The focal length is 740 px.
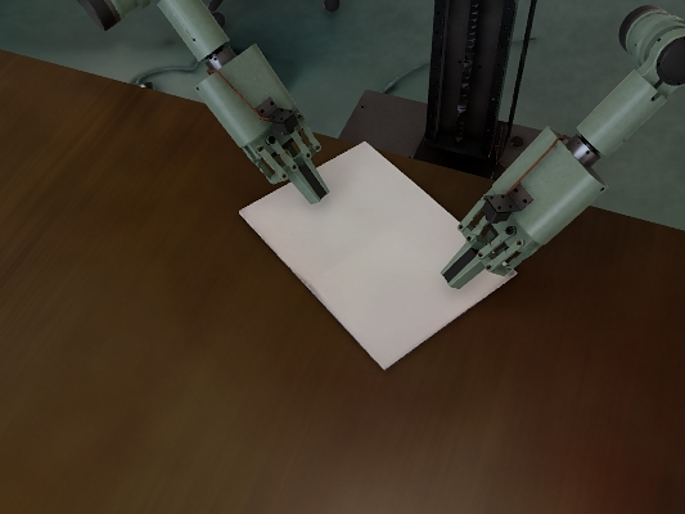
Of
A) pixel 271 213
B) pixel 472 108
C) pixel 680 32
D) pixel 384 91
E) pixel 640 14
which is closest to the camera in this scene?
pixel 680 32

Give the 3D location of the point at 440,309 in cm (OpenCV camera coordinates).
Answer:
(11.8, 6.3, 88.8)

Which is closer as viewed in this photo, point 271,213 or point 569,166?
point 569,166

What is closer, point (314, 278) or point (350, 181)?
point (314, 278)

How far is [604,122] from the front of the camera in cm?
76.5

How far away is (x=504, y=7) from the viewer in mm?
1243

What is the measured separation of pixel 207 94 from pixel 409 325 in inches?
14.58

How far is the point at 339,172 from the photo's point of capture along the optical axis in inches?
40.44

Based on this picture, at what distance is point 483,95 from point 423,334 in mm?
734

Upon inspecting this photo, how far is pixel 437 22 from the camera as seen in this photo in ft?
4.32

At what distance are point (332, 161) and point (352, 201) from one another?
81mm

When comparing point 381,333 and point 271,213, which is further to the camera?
point 271,213

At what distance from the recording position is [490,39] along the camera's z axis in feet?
4.41

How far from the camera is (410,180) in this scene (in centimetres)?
101.5

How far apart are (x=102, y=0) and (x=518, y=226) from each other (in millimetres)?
536

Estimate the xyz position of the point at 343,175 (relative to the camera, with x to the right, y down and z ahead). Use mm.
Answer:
(2, -113, 1024)

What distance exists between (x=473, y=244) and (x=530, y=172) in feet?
0.35

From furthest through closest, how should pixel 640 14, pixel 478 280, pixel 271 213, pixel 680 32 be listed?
1. pixel 271 213
2. pixel 478 280
3. pixel 640 14
4. pixel 680 32

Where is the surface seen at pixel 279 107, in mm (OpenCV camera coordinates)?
(-80, -190, 938)

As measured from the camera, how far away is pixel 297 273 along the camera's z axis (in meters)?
0.93

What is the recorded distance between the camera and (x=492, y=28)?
132.6 cm

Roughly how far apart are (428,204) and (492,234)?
13.5cm

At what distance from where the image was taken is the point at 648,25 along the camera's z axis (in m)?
0.76
